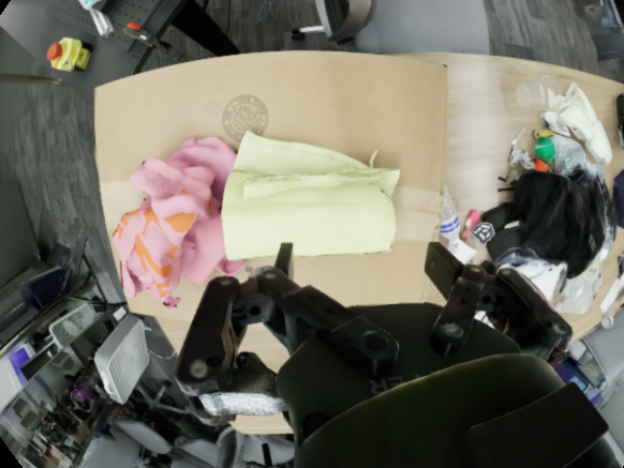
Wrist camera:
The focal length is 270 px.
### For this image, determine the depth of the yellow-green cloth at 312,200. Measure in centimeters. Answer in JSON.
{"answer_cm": 23.0}

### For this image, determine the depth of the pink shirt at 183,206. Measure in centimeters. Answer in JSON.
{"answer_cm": 22.2}

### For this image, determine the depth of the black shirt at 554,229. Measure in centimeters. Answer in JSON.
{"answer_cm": 50.1}

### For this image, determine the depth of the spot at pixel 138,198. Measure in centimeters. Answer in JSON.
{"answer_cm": 29.4}

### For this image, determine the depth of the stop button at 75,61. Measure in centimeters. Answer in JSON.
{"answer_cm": 32.2}

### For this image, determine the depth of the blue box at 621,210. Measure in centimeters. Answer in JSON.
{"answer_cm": 50.0}

